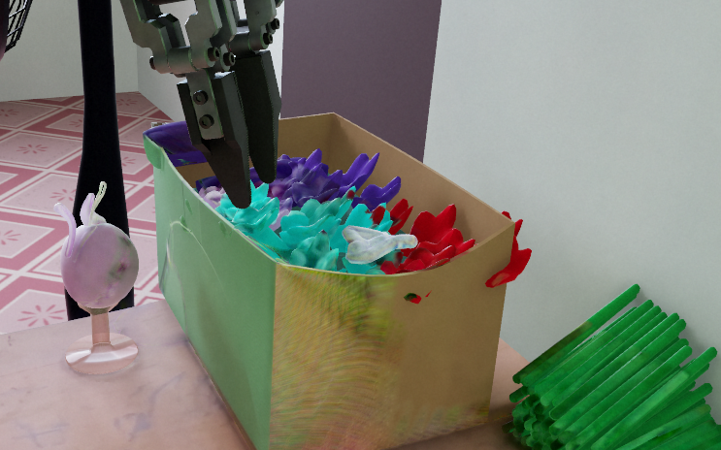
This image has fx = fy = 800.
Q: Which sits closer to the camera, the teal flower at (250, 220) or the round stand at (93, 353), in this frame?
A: For the teal flower at (250, 220) versus the round stand at (93, 353), closer to the camera is the teal flower.
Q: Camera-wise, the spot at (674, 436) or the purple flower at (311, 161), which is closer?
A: Between the spot at (674, 436) and the purple flower at (311, 161), the one more in the foreground is the spot at (674, 436).
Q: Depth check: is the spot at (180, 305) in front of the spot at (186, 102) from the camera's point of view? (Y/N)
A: N
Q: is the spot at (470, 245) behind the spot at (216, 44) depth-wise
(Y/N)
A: Y
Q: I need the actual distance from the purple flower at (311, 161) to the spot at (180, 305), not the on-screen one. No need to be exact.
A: The spot at (180, 305) lies at a distance from the purple flower at (311, 161) of about 0.15 meters.
